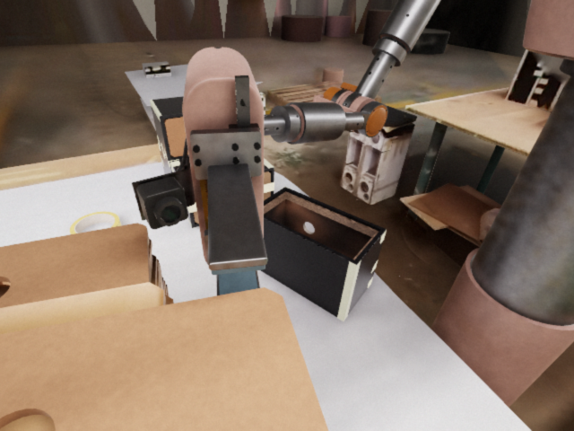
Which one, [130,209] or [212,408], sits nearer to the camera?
[212,408]

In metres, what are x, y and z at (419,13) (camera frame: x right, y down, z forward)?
(0.225, -0.345, 0.552)

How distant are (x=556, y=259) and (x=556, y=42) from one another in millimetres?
253

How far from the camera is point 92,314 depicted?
0.138 m

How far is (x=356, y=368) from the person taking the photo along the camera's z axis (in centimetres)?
47.4

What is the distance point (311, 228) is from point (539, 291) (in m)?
0.419

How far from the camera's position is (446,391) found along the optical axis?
1.493 feet

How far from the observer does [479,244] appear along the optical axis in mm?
1513

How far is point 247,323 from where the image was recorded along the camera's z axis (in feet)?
0.438

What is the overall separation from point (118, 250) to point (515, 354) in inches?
22.60

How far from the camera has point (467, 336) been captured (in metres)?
0.543

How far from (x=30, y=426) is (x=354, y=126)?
20.92 inches

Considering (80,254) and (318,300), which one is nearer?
(80,254)

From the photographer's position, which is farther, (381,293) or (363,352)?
(381,293)

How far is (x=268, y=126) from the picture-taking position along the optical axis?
42.8 cm

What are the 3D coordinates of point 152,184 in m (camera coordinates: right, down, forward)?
(-0.082, -0.019, 0.189)

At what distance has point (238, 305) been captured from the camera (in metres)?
0.141

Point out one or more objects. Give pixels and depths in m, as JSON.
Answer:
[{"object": "black box", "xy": [169, 104], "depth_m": 0.757}, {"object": "yellow tape roll", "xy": [96, 216], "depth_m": 0.712}]
